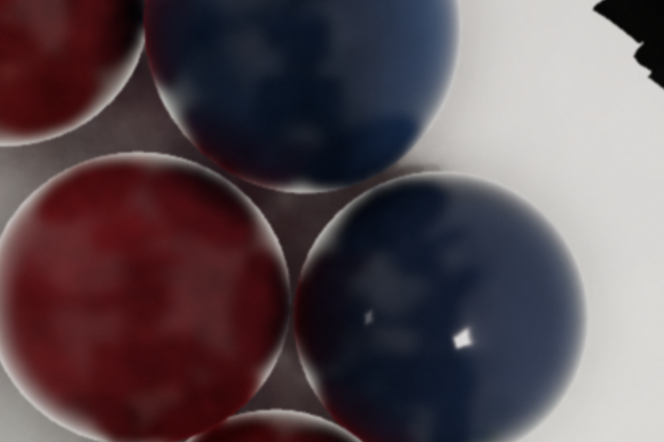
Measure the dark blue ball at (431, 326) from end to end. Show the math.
Physical span ≈ 3.3 cm
Edge pixels: (337, 421), (544, 214)
Span in the image = √((544 - 337)² + (421 - 214)²) = 293 px
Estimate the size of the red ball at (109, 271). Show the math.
Physical span ≈ 3.3 cm
Edge pixels: (32, 194), (244, 405)
Span in the image = √((244 - 32)² + (405 - 194)²) = 299 px
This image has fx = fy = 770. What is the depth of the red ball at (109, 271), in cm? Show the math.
Depth = focal length × physical span / span in the image = 770 × 3.3 / 299 = 8.5 cm
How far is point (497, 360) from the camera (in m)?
0.08
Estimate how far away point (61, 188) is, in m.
0.08
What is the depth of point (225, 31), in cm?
7.3
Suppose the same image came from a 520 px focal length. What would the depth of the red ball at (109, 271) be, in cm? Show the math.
Depth = focal length × physical span / span in the image = 520 × 3.3 / 299 = 5.7 cm
